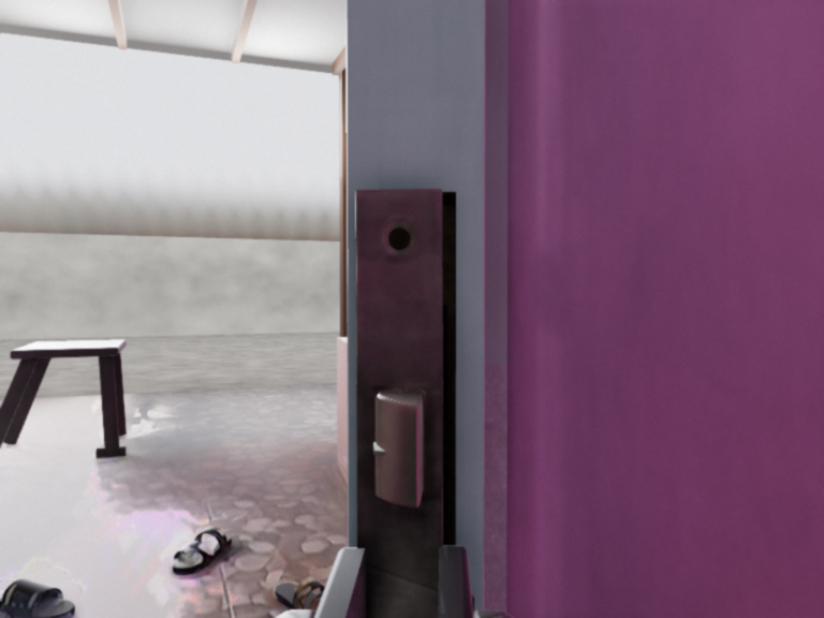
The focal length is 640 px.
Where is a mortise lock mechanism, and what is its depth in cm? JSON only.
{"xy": [416, 366], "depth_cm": 15.2}
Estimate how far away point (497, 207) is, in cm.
96.7
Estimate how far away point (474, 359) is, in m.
0.172
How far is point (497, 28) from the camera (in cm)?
96.0
